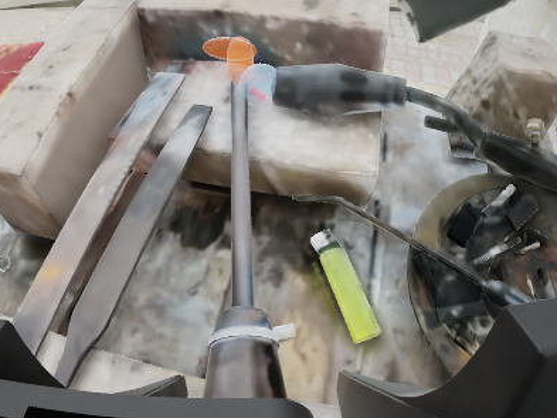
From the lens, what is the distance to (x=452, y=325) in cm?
24.1

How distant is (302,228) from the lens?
0.31 meters

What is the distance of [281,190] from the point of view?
1.025 ft

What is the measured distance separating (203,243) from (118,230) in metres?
0.08

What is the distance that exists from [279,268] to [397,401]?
0.20m

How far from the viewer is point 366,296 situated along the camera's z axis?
0.28m

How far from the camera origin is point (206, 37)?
31.3 centimetres

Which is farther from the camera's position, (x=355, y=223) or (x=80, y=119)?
(x=355, y=223)

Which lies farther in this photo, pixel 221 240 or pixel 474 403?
pixel 221 240

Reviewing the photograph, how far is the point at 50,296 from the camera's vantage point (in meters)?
0.20

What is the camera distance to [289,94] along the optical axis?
279 millimetres

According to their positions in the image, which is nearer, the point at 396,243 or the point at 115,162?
the point at 115,162

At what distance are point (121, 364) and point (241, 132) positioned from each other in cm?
15.5

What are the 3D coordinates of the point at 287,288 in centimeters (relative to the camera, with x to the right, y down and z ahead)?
(0.6, 5.4, 28.1)

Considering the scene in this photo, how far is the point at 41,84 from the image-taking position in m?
0.25

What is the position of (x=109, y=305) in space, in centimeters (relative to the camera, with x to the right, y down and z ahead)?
(-8.7, 5.1, 20.1)

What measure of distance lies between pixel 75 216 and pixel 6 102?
0.10 m
